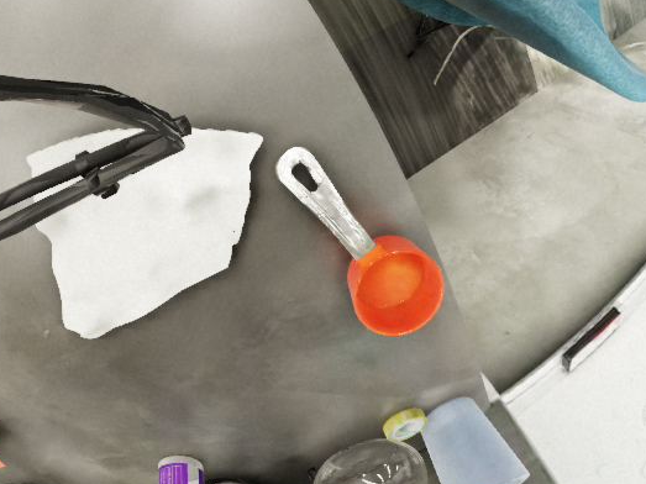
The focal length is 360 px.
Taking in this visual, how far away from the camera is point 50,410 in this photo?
0.222 m

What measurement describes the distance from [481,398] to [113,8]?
1.609ft

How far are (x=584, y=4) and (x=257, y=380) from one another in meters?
0.865

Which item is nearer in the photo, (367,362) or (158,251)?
(158,251)

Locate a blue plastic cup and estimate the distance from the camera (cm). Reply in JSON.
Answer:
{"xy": [462, 447], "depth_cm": 29.8}

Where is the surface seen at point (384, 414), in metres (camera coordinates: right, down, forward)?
(0.064, 0.174, 0.330)

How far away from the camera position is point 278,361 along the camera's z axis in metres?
0.250

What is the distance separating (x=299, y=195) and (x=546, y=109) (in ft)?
4.252

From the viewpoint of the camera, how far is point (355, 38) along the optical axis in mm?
934

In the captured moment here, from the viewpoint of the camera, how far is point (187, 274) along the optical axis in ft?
0.613

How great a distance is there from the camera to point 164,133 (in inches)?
2.37

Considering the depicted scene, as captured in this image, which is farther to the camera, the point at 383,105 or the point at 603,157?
the point at 383,105

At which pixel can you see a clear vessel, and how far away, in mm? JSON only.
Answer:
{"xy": [361, 479], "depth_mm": 297}

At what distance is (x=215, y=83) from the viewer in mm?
152

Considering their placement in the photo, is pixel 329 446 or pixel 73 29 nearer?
pixel 73 29

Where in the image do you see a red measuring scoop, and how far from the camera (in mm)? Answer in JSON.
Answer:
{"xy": [414, 283], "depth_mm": 227}

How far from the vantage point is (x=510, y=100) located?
1.165 m

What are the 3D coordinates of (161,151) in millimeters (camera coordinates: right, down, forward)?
(-33, -19, 66)

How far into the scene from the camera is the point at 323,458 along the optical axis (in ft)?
1.149

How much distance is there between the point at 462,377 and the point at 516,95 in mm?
1238
